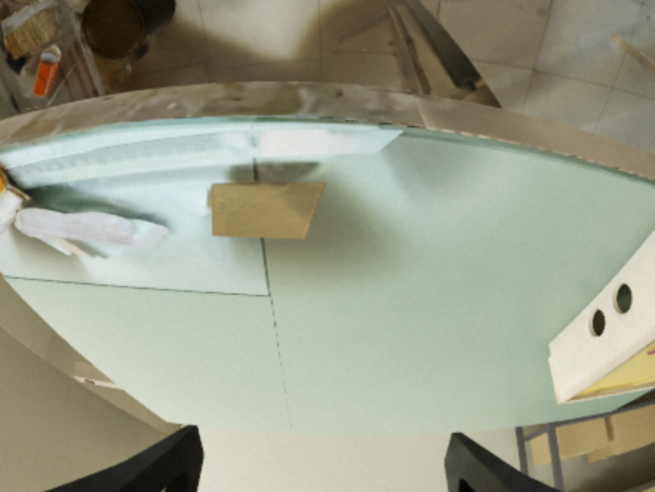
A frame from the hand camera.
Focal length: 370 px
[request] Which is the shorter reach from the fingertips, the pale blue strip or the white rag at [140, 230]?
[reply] the pale blue strip
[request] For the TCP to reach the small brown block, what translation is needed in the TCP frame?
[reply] left: 2.6 centimetres, up: 5.1 centimetres, forward: 12.4 centimetres
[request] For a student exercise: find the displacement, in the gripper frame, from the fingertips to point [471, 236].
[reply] right: 8.9 centimetres, up: 3.7 centimetres, forward: 13.3 centimetres
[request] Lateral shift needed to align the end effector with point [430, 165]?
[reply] right: 5.1 centimetres
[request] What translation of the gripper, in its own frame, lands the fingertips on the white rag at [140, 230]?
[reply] left: 11.6 centimetres, up: 4.5 centimetres, forward: 11.9 centimetres
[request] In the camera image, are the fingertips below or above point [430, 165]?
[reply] below
